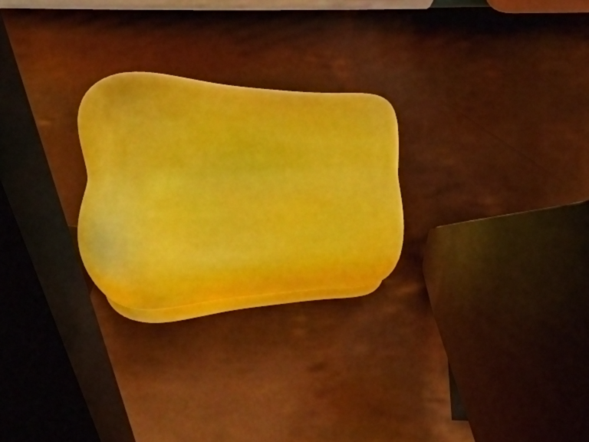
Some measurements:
As the crow flies, the yellow toy bell pepper near column 162, row 182 to point column 164, row 67 is 0.057m.
The direct distance between point column 507, row 299 and point column 459, row 334 works out to 0.024m.
Of point column 41, row 32 and the yellow toy bell pepper near column 162, row 182, the one with the larger depth is point column 41, row 32.
The camera sees point column 164, row 67 at a depth of 0.140m.
Depth-wise, of point column 507, row 299 and point column 569, row 94, the nearer is point column 507, row 299.
Between point column 459, row 334 and point column 228, row 341, the one lying at greater depth is point column 228, row 341.
